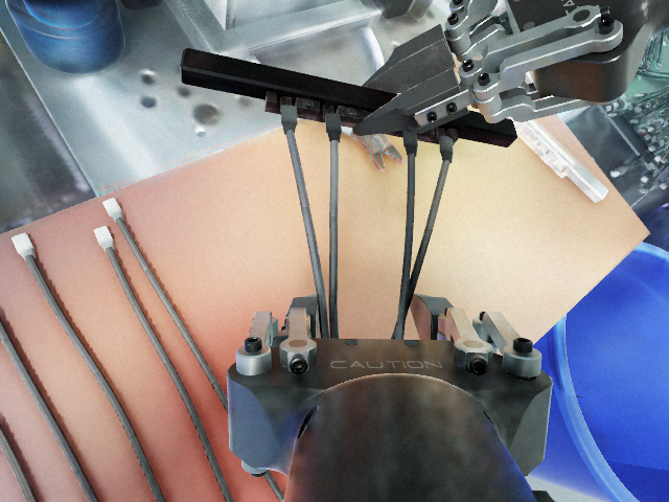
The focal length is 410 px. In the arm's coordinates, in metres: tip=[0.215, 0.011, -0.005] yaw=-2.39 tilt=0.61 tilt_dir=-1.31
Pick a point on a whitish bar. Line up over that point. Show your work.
Whitish bar: at (564, 160)
Going straight down, the gripper lands at: (332, 317)
Offset right in the image: about 0.236 m
Offset up in the image: about 0.171 m
Image right, in the arm's axes = (cos(yaw), sin(yaw)) = (cos(-2.39), sin(-2.39)) = (-0.731, -0.683)
Image up, in the arm's axes = (-sin(yaw), cos(yaw)) = (0.683, -0.731)
Move = offset right * image right + offset up * image up = 0.236 * (-0.731, -0.683) + 0.171 * (0.683, -0.731) = (-0.056, -0.286) m
Goal = tip + move = (0.215, 0.011) + (-0.056, -0.286) = (0.159, -0.275) m
Distance to move = sqrt((-0.056)^2 + (-0.286)^2) = 0.291 m
Lined up to begin with (within 0.02 m)? 0.291 >= 0.02, so no
